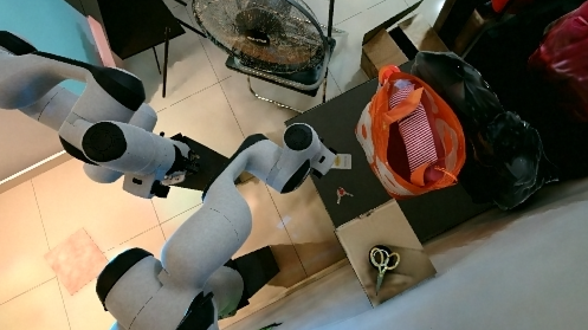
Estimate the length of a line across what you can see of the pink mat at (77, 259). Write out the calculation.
True size ≈ 24.9 cm
Opposite edges: (56, 275), (96, 246)
Size in pixels = √((96 − 56)² + (275 − 246)²) = 49 px
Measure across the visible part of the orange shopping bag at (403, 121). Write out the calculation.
True size ≈ 42.7 cm
Opposite edges: (379, 72), (437, 189)
Size in pixels = √((437 − 379)² + (189 − 72)²) = 131 px
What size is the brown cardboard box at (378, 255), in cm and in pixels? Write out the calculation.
True size ≈ 16.3 cm
Opposite edges: (352, 269), (416, 236)
Size in pixels = √((416 − 352)² + (269 − 236)²) = 72 px
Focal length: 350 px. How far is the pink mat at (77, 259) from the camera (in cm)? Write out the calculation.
Depth = focal length × true size / size in pixels = 350 × 24.9 / 49 = 177.9 cm
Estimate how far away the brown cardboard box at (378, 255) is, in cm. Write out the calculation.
Depth = focal length × true size / size in pixels = 350 × 16.3 / 72 = 79.2 cm
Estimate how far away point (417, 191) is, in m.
0.94
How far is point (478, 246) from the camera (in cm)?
84.4
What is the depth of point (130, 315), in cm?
57.0
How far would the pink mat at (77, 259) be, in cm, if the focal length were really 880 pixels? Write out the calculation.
Depth = focal length × true size / size in pixels = 880 × 24.9 / 49 = 447.2 cm
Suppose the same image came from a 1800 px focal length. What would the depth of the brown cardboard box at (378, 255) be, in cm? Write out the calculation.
Depth = focal length × true size / size in pixels = 1800 × 16.3 / 72 = 407.5 cm
